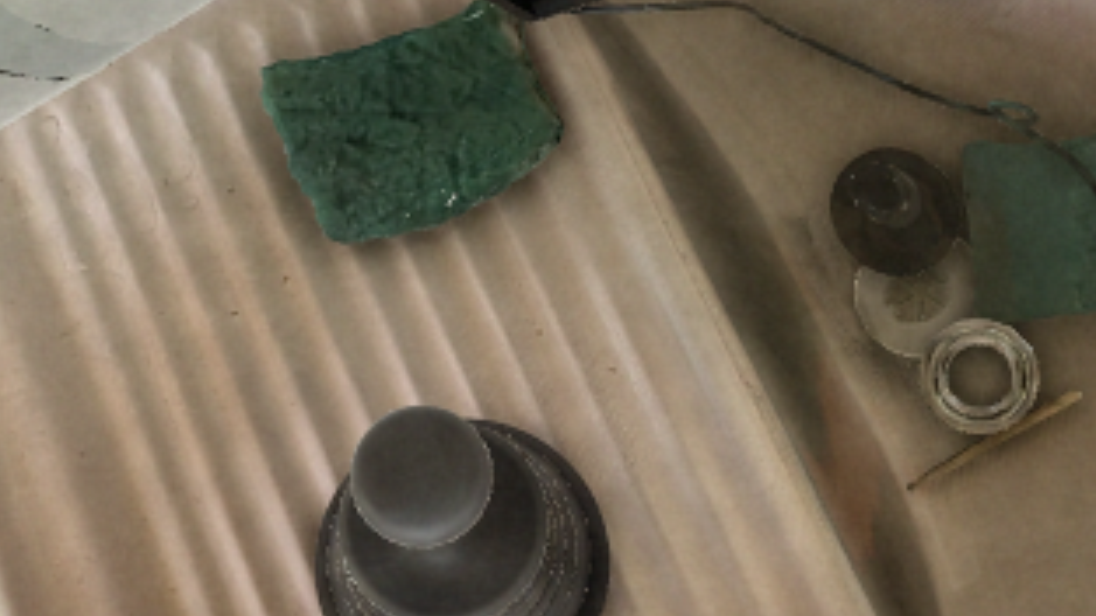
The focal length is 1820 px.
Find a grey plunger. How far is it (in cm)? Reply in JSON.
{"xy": [460, 614], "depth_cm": 58.8}
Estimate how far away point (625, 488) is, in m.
0.69
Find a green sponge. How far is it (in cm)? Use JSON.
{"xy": [446, 113], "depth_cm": 71.5}
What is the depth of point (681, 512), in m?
0.68
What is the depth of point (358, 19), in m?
0.75
